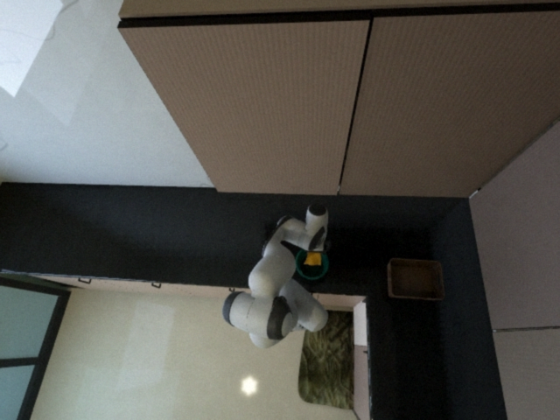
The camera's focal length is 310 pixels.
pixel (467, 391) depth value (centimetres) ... 134
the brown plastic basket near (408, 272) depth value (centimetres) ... 156
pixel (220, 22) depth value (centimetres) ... 54
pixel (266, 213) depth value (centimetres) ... 175
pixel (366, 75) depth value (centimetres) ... 62
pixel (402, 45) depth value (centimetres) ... 55
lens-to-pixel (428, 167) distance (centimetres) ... 92
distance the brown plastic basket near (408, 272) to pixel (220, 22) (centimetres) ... 142
